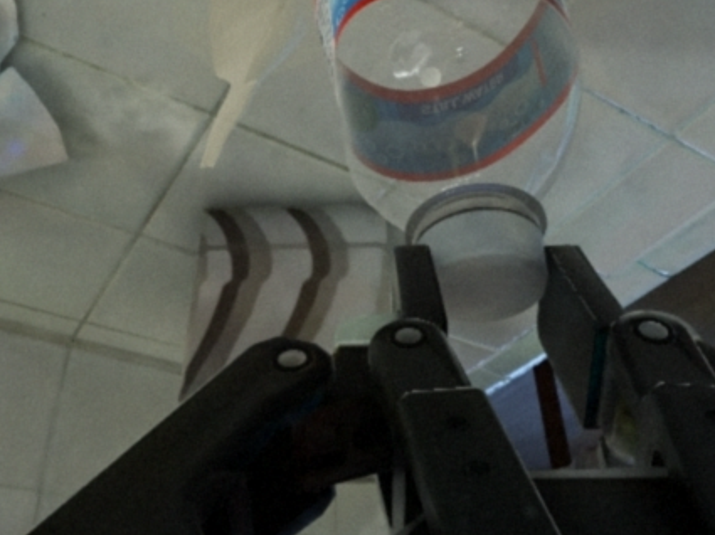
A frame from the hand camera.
Which is closest to the camera between the point at (61, 195) and the clear water bottle near (466, 108)?
1) the point at (61, 195) 2) the clear water bottle near (466, 108)
2

What is the distance between the point at (78, 170) and the clear water bottle near (466, 108), measured point to point?
1) 7.4in 2) 13.1in 3) 2.4in 4) 4.2in
2

The point at (407, 286) — depth?
1) 5.8in 2) 3.6in
1

Do you think the point at (93, 330) or the point at (78, 170) is closer to the camera?
1) the point at (93, 330) 2) the point at (78, 170)
2

What's the depth to the point at (693, 76)?
1) 16.2in 2) 30.7in
1

If I'm looking through this camera, how far away is the point at (66, 31)?
1) 7.1in 2) 14.9in
2

Estimate, in the real 3D scene, the distance from the point at (66, 31) to the point at (93, 330).
1) 16.6in 2) 6.3in 3) 10.2in
3

